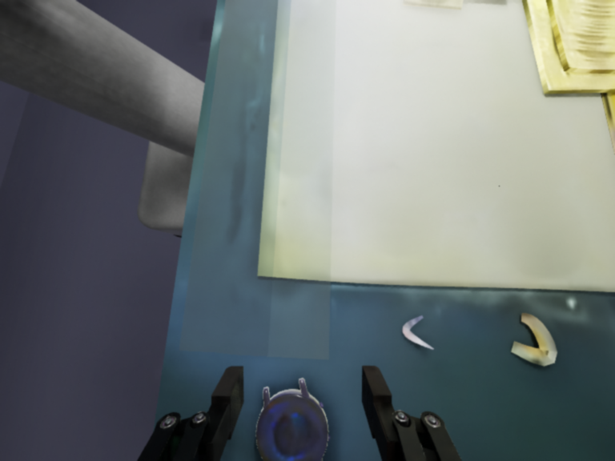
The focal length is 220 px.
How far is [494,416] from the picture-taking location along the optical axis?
15.1cm

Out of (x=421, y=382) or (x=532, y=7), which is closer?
(x=421, y=382)

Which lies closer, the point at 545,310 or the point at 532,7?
the point at 545,310

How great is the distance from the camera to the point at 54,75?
1.075ft

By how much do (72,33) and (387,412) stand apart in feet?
1.888

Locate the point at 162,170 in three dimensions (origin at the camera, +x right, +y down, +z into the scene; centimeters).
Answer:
(-47.3, -19.4, 69.9)

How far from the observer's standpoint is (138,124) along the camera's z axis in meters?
0.423

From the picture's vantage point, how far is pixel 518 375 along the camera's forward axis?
6.09 inches

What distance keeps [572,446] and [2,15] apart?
0.725m

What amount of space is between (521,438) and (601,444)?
5.3cm

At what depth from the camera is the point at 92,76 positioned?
34.6 cm

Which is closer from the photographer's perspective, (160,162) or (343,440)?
(343,440)

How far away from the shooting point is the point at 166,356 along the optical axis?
0.162 metres

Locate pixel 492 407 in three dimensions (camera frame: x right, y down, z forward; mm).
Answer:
(131, 125, 152)

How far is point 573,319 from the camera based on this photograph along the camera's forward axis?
160mm

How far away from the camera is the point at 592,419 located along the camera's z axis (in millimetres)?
149

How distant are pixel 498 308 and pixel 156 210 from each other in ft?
2.668
